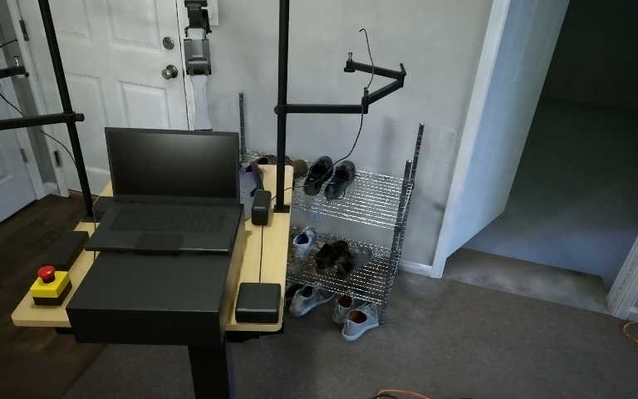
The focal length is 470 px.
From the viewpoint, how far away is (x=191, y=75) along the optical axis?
1.720 metres

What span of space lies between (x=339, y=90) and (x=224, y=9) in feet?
2.096

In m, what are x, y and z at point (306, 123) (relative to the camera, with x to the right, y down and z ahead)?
(-0.064, -0.377, 2.354)

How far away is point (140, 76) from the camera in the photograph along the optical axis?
8.151 ft

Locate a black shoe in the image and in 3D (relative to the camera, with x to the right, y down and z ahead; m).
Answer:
[335,189], at (0.071, -0.042, 2.080)

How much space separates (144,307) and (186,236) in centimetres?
25.3

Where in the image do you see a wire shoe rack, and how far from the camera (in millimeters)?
(399,229), 1966 millimeters

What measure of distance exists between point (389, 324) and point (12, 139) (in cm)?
238.4

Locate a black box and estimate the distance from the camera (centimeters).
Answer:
(257, 301), 120.0 centimeters

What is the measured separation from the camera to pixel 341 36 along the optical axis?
82.30 inches

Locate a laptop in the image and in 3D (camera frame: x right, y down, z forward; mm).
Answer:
(207, 160), at (-319, -110, 1356)

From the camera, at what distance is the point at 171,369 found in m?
2.004

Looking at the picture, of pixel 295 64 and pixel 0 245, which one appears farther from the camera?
pixel 0 245

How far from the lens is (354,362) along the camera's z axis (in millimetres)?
2082

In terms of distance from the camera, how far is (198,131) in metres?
1.324

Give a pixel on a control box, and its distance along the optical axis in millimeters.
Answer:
[147,295], 1103 millimeters

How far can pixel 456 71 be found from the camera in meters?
2.027

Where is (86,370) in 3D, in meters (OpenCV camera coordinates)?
(-0.968, 0.712, 1.980)

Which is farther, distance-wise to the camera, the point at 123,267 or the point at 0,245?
the point at 0,245

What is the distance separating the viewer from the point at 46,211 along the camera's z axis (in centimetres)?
293.5

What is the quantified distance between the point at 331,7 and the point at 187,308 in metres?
1.486

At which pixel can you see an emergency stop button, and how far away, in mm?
(48, 286), 1195 mm
